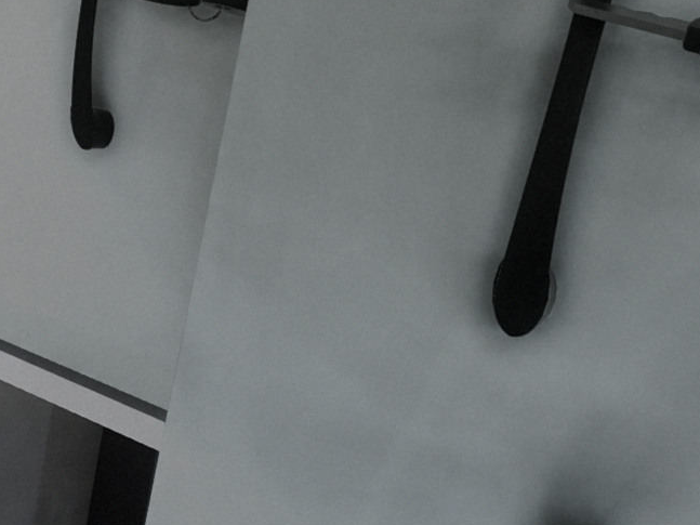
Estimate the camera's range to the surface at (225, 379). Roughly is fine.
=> 22 centimeters.
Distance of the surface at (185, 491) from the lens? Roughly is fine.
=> 22 centimeters.
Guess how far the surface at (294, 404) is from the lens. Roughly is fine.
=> 21 centimeters.
